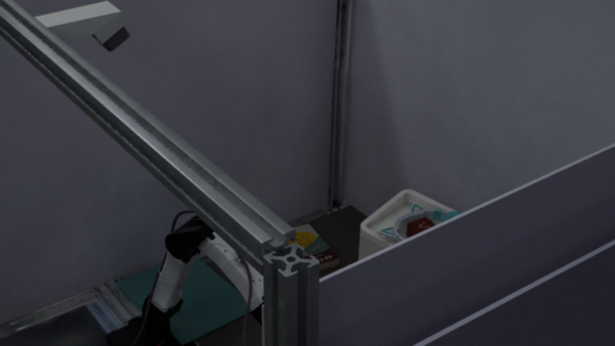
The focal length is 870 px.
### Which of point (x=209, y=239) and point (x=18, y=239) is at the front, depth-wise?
point (x=209, y=239)

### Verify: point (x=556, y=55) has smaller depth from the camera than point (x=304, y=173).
yes

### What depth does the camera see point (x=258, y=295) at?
Point (x=258, y=295) sits about 1.81 meters away.

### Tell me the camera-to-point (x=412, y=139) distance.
Depth: 2.37 meters.

